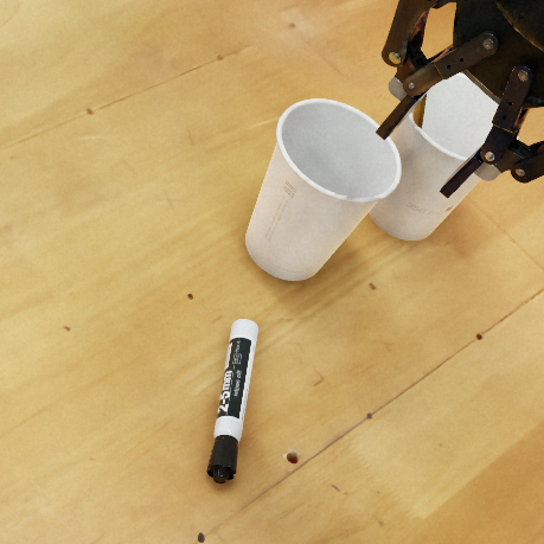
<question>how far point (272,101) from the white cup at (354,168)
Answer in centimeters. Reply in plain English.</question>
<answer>The straight-line distance between point (272,101) and the white cup at (354,168) is 14.6 centimetres.</answer>
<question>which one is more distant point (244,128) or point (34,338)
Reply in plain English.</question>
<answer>As for point (244,128) and point (34,338), the farther away is point (244,128).</answer>
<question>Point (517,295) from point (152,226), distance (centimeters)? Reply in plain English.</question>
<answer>The actual distance between point (517,295) and point (152,226) is close to 28.8 centimetres.</answer>
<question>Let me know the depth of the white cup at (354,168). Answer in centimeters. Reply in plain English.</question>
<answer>Measured from the camera, the white cup at (354,168) is 95.8 centimetres away.</answer>
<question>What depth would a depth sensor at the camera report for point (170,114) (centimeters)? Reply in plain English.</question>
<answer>The depth at point (170,114) is 103.0 centimetres.</answer>
